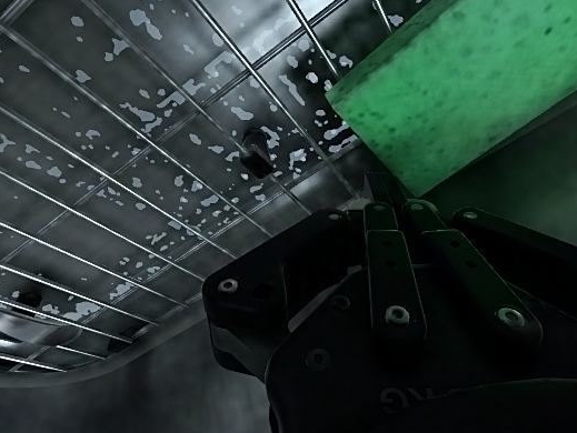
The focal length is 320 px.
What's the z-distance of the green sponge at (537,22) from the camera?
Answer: About 104mm
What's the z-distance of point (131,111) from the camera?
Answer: About 160mm
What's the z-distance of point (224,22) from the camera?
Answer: About 135mm
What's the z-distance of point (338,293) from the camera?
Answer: About 89mm
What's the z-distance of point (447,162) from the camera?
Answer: About 149mm
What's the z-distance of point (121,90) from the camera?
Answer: About 152mm
